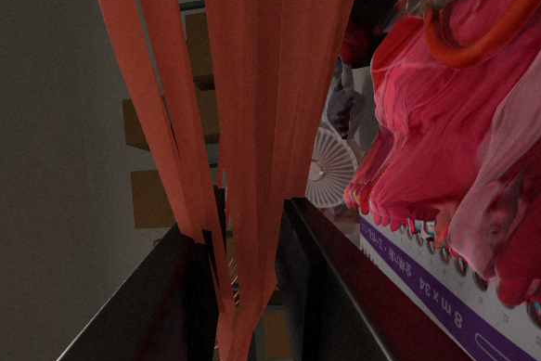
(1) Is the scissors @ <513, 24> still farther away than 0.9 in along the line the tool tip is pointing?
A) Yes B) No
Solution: A
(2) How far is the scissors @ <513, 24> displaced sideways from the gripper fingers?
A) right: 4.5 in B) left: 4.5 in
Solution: A
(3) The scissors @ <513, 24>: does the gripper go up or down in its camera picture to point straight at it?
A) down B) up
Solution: B
